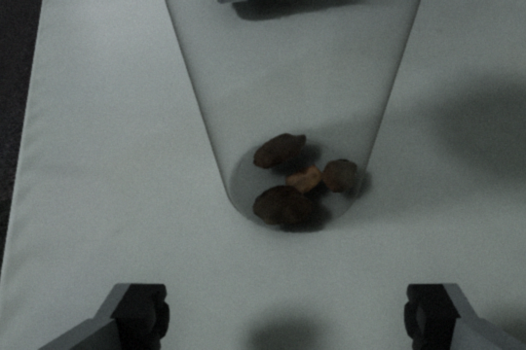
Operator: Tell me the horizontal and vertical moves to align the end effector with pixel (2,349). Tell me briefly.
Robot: Move 112mm to the left and 37mm down to align with pixel (2,349).
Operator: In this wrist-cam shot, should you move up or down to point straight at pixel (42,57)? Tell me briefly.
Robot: Up, in the camera frame.
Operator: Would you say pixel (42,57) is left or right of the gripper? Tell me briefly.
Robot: Left for pixel (42,57).
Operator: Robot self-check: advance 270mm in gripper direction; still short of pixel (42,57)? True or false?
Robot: False
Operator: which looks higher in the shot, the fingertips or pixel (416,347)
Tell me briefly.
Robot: The fingertips are higher in the shot.
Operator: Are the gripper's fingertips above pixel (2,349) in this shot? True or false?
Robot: True.
